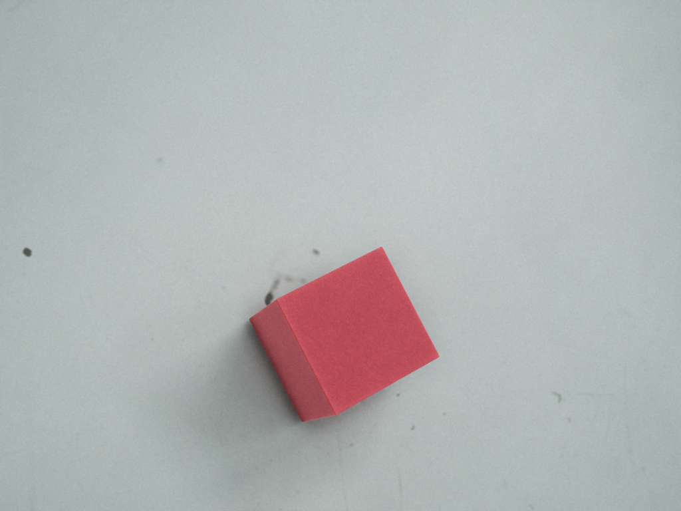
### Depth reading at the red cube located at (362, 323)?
38.8cm, roughly.

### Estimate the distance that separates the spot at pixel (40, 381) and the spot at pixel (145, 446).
Around 5.0cm.

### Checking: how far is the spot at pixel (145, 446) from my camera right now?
Around 40.3cm.

